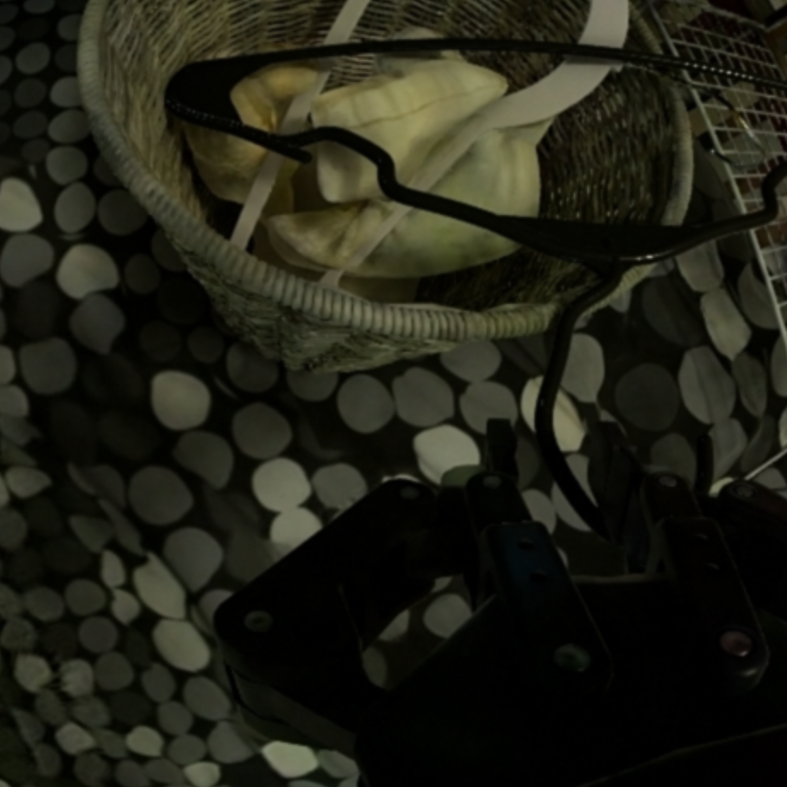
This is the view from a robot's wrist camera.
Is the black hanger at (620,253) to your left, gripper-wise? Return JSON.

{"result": false}

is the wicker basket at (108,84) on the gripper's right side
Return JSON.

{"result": false}

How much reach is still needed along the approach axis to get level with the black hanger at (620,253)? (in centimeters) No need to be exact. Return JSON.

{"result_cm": 4}

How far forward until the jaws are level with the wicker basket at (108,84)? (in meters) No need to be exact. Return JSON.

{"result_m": 0.03}

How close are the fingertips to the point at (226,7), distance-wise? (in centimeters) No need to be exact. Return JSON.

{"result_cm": 29}

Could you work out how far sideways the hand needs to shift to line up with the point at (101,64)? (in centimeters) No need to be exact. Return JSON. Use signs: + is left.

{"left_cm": 16}

